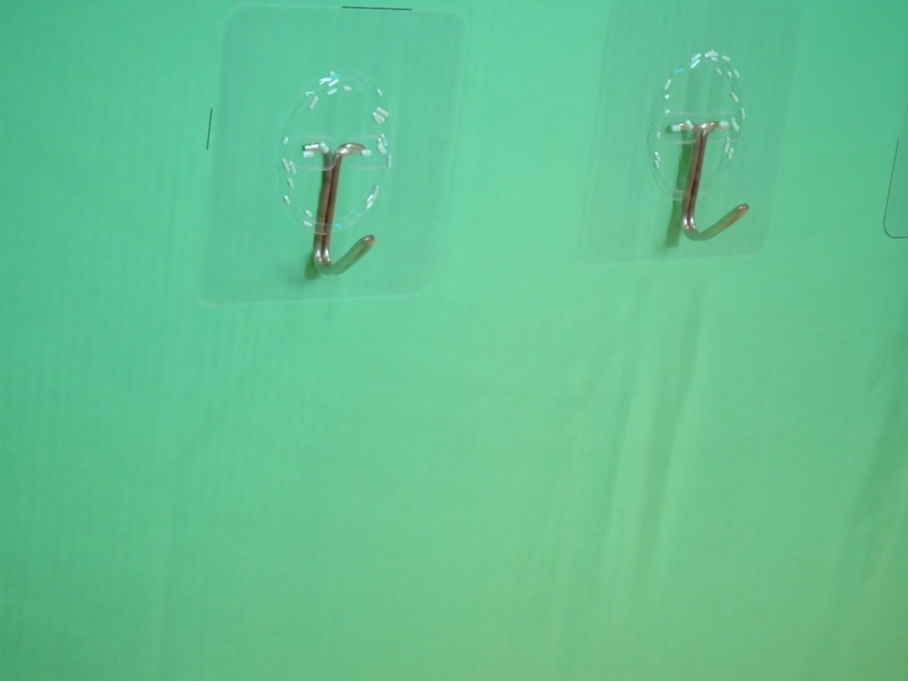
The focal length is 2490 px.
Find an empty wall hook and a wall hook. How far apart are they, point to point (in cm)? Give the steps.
Empty wall hook: pixel (325, 158), depth ≈ 48.1 cm
Wall hook: pixel (682, 126), depth ≈ 53.3 cm
Offset in the image plane ≈ 7.4 cm
Depth offset = 53.3 - 48.1 = 5.2 cm
Total distance = √(offset in the image plane² + depth offset²) = √(7.4² + 5.2²) = 9.0 cm
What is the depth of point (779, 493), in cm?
59.5
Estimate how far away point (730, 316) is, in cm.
56.7
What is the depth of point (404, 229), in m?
0.505
